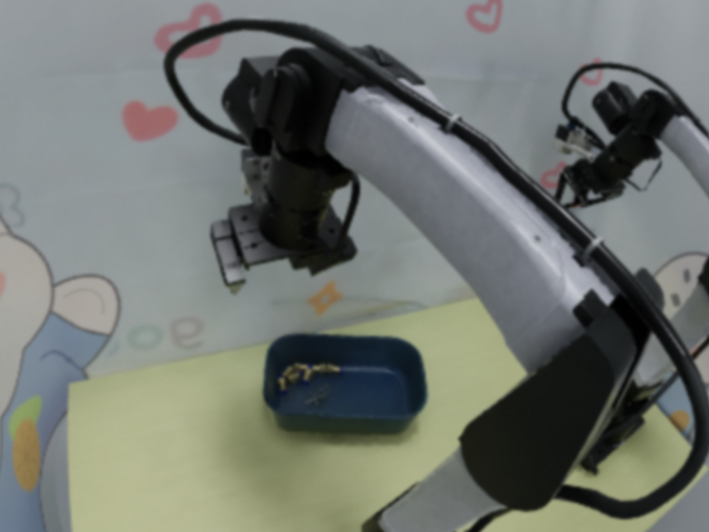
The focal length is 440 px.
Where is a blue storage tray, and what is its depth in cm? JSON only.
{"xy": [393, 402], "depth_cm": 71.6}
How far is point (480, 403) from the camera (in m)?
0.722
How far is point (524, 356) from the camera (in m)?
0.198
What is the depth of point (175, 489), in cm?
56.8
